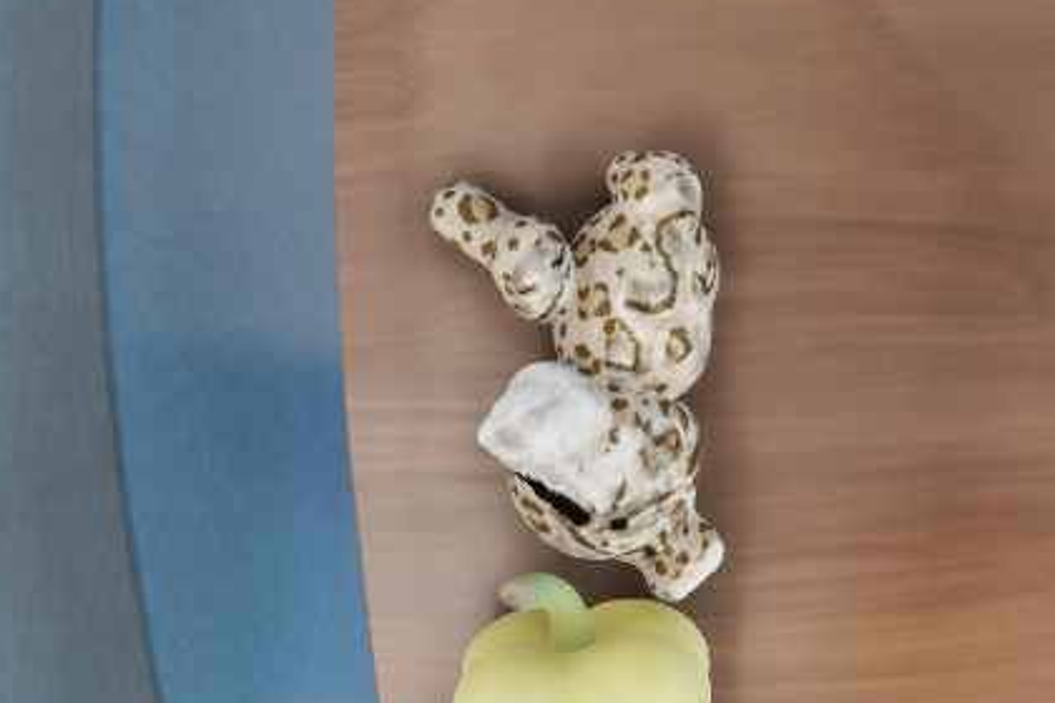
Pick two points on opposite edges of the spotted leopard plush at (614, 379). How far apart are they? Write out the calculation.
Physical size ~ 3.7 cm
Edge pixels: (492, 407), (705, 360)
Size in pixels = sqrt((705 - 492)**2 + (407 - 360)**2) = 218 px
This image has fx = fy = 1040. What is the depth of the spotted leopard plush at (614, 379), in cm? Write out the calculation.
Depth = focal length * physical size / size in pixels = 1040 * 3.7 / 218 = 17.7 cm
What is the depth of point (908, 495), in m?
0.198
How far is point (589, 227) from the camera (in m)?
0.178
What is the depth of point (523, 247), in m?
0.168
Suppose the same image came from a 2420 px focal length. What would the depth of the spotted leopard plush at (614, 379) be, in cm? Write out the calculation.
Depth = focal length * physical size / size in pixels = 2420 * 3.7 / 218 = 41.1 cm
